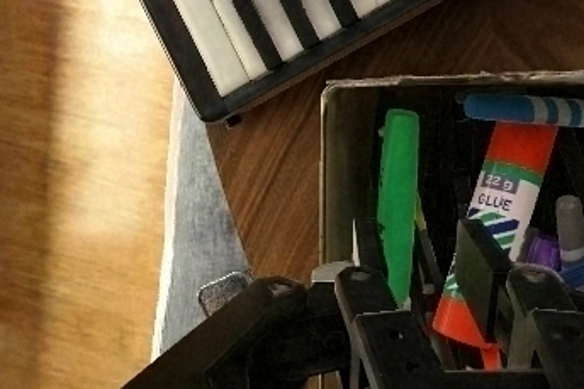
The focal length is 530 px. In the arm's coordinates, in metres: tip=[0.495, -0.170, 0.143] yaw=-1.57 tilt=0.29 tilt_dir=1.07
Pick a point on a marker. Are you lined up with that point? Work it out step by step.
Marker: at (544, 114)
Going straight down, the gripper lands at: (436, 182)
Gap right in the image ≈ 0.044 m
Gap up in the image ≈ 0.041 m
Image right, in the arm's axes = (cos(yaw), sin(yaw)) = (cos(-1.57), sin(-1.57)) = (0.001, -1.000)
Image up, in the arm's axes = (-sin(yaw), cos(yaw)) = (1.000, 0.001)
Move = gap right · image right + gap up · image up = 0.044 · (0.001, -1.000) + 0.041 · (1.000, 0.001) = (0.041, -0.044) m
Target = tip + move = (0.495, -0.170) + (0.041, -0.044) = (0.536, -0.214) m
Distance to move = √(0.041² + (-0.044)²) = 0.060 m
Lined up (within 0.02 m)? 0.060 ≥ 0.02, so no
